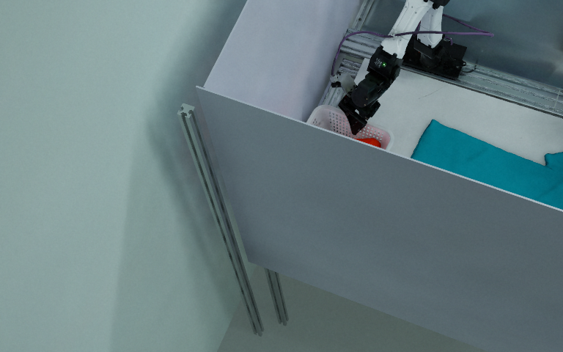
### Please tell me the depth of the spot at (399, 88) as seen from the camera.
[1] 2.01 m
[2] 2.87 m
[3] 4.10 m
[2] 2.87 m

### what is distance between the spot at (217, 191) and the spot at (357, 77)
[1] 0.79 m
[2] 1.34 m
[1] 0.79 m

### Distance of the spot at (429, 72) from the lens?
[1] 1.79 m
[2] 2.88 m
[2] 2.88 m

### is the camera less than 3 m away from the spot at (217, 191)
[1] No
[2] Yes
[2] Yes

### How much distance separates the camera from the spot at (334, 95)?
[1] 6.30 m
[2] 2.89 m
[2] 2.89 m

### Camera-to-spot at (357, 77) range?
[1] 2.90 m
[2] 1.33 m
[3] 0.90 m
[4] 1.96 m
[1] 2.90 m

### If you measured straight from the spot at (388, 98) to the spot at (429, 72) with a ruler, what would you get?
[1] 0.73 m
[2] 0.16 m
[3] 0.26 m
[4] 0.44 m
[2] 0.16 m

